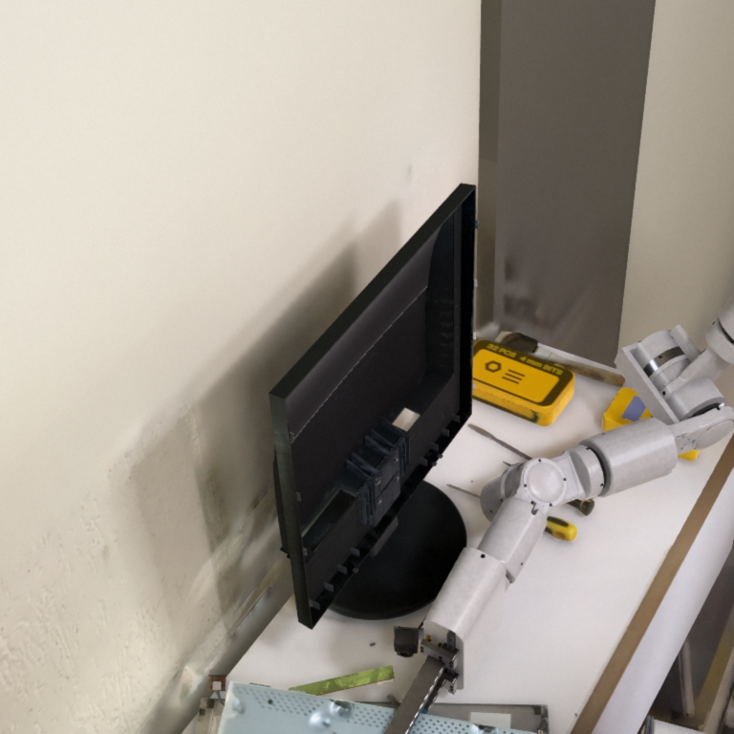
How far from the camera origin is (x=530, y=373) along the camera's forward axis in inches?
69.64

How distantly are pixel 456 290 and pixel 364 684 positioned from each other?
1.472 feet

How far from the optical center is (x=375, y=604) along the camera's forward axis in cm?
152.2

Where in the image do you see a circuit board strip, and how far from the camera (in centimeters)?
(340, 684), 139.8 centimeters

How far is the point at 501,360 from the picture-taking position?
1790mm

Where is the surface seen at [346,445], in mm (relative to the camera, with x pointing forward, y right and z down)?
(1471, -22, 86)

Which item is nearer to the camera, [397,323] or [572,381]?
[397,323]

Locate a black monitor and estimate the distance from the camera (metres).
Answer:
(354, 454), 1.484 metres

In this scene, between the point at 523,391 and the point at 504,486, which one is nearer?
the point at 504,486

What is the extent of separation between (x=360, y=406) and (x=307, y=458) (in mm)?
113

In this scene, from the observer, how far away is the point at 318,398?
1.35m

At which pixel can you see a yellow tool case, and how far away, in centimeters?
(536, 393), 173.9 centimeters

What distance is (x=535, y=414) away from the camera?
5.687 ft

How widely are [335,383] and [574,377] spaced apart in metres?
0.48

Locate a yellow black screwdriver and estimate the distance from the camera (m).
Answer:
(559, 525), 1.585 m

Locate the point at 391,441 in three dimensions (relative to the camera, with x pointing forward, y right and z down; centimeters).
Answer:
(152.0, 2.8, 8.4)

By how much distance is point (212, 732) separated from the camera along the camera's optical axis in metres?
1.40

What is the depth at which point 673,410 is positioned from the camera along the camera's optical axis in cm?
160.3

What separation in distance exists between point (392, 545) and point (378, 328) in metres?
0.29

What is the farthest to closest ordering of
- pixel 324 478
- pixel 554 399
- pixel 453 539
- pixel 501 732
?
pixel 554 399 > pixel 453 539 > pixel 324 478 > pixel 501 732

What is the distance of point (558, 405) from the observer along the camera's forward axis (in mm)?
1741
